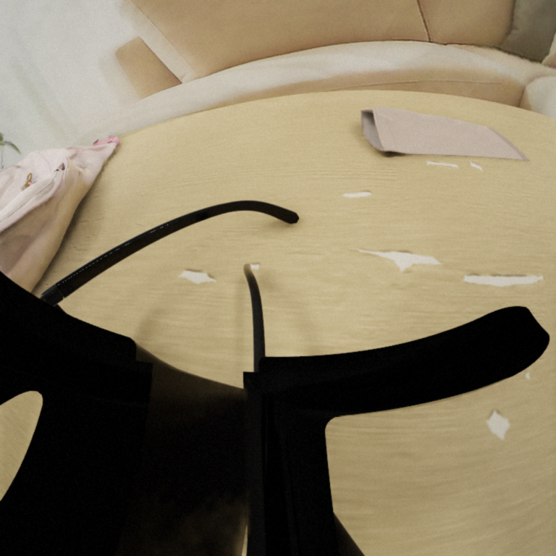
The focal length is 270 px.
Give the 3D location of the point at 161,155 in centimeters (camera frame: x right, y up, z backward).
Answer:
(-15.5, 16.3, -31.4)

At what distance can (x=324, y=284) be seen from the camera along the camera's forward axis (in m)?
0.139

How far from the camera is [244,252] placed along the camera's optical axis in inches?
6.50

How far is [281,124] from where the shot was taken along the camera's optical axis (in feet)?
0.948

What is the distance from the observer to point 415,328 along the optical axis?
0.372 ft

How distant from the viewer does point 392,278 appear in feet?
0.434

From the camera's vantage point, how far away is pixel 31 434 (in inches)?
4.23

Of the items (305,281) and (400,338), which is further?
(305,281)

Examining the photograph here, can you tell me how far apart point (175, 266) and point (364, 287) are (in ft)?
0.387

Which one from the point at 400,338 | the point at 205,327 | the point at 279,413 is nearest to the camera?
the point at 279,413

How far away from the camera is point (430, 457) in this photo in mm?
78

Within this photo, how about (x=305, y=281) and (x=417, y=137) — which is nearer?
(x=305, y=281)

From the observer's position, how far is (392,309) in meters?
0.122

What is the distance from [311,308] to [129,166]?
340 millimetres

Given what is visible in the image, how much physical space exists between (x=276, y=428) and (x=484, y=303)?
11.6cm

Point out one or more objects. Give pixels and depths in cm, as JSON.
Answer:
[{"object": "pale pink pouch", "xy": [386, 133], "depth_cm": 19.9}, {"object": "dark glasses", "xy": [137, 242], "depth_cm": 12.0}]

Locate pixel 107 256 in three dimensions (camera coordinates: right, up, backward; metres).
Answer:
(-0.081, 0.010, -0.112)

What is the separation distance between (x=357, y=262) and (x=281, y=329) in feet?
0.181
